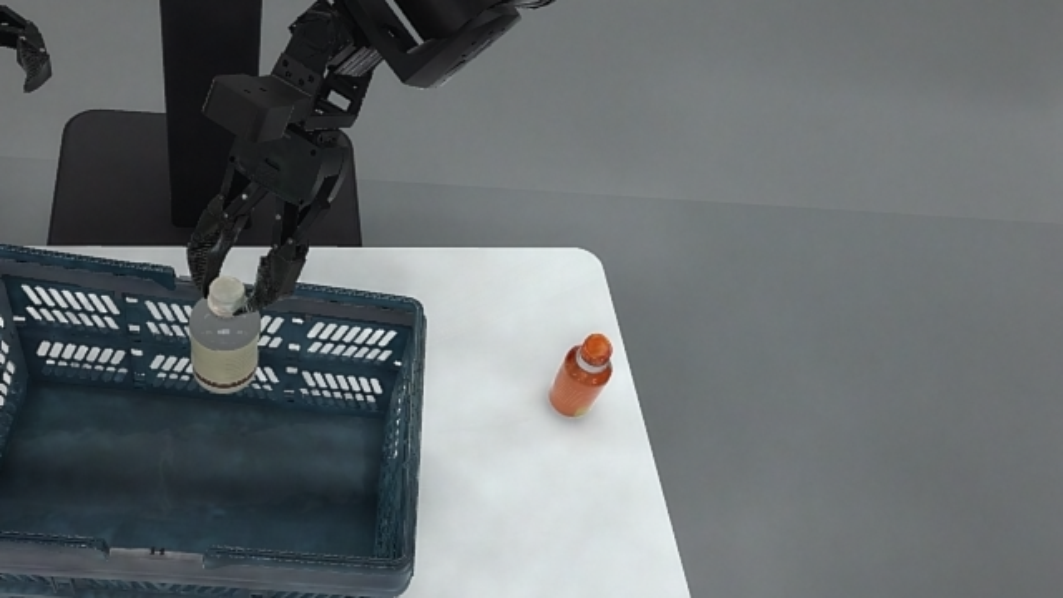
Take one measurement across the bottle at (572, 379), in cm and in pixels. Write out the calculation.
Real size: about 6.2 cm
Endpoints: (556, 370), (598, 395)
Size in pixels = sqrt((598 - 556)^2 + (395 - 370)^2) = 49 px
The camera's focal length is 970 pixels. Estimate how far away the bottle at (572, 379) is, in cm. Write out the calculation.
Depth = focal length * real size / size in pixels = 970 * 6.2 / 49 = 122.7 cm
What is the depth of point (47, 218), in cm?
215.1
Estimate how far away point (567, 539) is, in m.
1.188
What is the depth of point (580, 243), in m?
2.552
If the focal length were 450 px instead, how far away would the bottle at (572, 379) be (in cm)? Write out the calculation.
Depth = focal length * real size / size in pixels = 450 * 6.2 / 49 = 56.9 cm
